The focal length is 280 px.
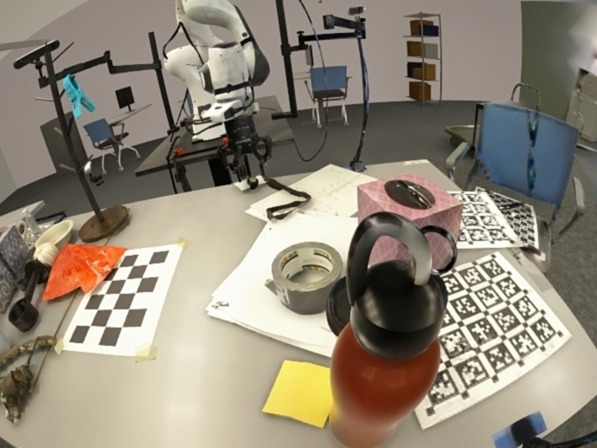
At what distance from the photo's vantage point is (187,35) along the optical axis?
74.0 centimetres

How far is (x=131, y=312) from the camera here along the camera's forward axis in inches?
16.20

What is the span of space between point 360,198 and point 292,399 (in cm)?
29.4

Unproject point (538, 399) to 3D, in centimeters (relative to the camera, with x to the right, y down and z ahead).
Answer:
(29.5, 21.7, 20.2)

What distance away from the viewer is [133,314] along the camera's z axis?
408 mm

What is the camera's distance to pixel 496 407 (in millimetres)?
218

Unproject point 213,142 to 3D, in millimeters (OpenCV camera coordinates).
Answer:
(-326, -310, 1000)

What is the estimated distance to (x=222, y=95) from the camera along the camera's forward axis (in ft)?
1.845

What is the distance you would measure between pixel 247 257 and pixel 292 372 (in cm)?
24.1

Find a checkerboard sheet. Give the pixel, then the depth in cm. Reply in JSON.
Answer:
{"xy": [121, 320], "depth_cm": 39.7}

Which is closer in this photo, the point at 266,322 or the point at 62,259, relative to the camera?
the point at 266,322

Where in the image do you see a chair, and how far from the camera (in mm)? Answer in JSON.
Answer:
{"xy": [528, 140], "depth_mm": 876}

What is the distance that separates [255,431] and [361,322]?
24.9cm

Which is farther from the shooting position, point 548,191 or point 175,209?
point 548,191

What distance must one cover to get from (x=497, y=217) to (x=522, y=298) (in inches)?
9.19

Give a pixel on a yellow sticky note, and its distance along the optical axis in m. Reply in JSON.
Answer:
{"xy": [298, 395], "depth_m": 0.281}

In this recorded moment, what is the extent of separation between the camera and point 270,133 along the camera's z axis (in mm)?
1028

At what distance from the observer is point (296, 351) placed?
0.338 meters

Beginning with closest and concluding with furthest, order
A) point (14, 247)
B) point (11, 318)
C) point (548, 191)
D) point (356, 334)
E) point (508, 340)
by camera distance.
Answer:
point (356, 334)
point (508, 340)
point (11, 318)
point (14, 247)
point (548, 191)

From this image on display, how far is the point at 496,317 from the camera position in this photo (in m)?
0.317
